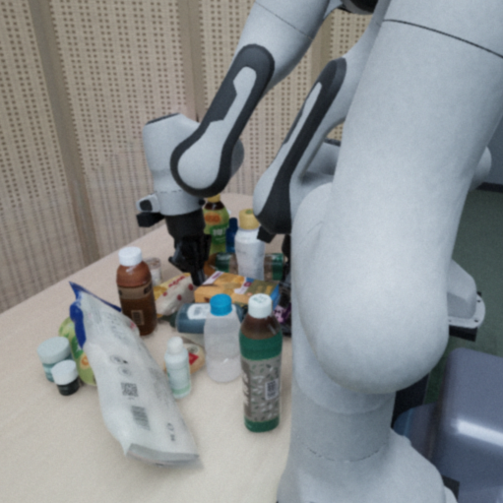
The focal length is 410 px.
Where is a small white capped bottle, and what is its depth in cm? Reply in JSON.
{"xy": [180, 381], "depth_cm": 64.9}
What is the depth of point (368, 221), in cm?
28.5
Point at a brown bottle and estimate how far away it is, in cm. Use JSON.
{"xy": [143, 309], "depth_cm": 77.0}
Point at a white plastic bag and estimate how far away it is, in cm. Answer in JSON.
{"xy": [124, 394], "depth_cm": 54.1}
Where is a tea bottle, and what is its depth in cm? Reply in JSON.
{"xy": [255, 362], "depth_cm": 54.7}
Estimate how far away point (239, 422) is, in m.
0.627
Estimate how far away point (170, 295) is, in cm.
84.5
